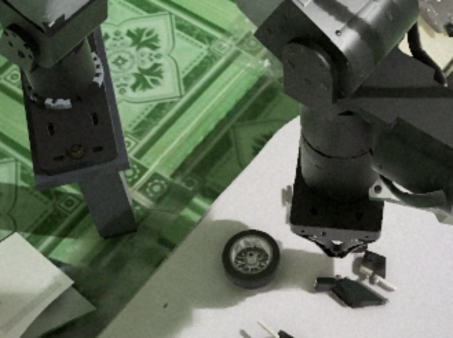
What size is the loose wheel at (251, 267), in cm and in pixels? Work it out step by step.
True span ≈ 5.1 cm
Edges: (251, 229), (251, 289)
Span in the image = 289 − 229 = 60 px
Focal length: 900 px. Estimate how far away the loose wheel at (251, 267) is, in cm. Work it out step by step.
Depth = focal length × true span / span in the image = 900 × 5.1 / 60 = 76.5 cm
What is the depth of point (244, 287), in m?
0.756
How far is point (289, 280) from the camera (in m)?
0.767
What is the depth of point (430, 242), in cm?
79.2
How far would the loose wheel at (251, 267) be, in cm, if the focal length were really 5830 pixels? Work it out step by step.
Depth = focal length × true span / span in the image = 5830 × 5.1 / 60 = 495.5 cm
